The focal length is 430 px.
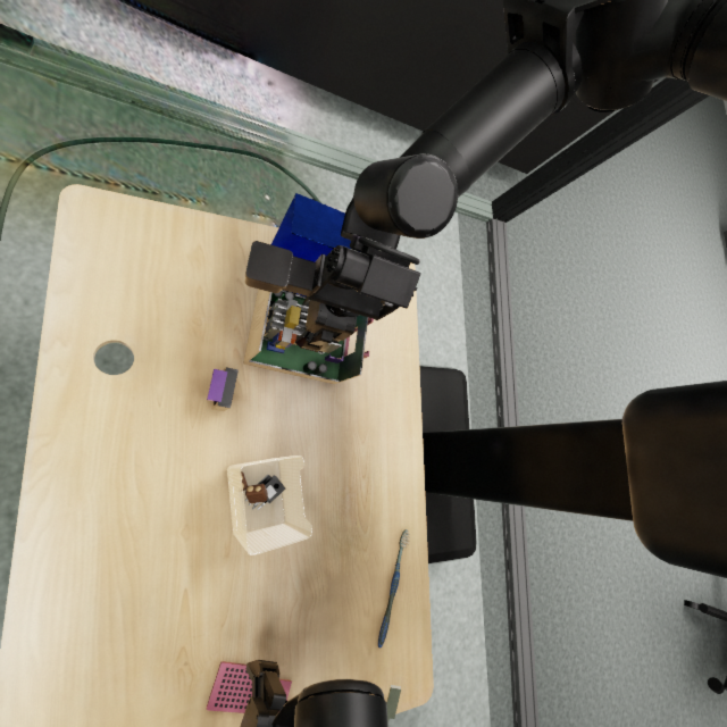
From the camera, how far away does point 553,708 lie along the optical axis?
5.135ft

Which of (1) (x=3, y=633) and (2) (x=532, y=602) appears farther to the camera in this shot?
(2) (x=532, y=602)

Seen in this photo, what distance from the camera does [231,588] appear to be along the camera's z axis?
0.618 metres

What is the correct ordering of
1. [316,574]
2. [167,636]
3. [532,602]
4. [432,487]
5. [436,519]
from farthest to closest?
[532,602], [436,519], [432,487], [316,574], [167,636]

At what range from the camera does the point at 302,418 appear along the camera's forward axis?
712mm

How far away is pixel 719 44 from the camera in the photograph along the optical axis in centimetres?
36.3

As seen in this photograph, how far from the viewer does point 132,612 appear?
0.560 m

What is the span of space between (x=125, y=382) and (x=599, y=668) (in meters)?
2.037

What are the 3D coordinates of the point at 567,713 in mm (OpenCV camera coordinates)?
(748, 1285, 1588)

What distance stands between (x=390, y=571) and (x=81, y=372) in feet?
1.856

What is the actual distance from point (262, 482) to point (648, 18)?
685 mm

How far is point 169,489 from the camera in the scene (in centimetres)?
60.5

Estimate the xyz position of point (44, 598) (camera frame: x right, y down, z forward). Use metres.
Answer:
(-0.385, 0.283, 0.523)

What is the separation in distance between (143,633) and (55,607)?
0.110 metres

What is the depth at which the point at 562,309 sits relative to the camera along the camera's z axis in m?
1.995

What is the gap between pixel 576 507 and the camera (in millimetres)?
704

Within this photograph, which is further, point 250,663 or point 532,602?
point 532,602
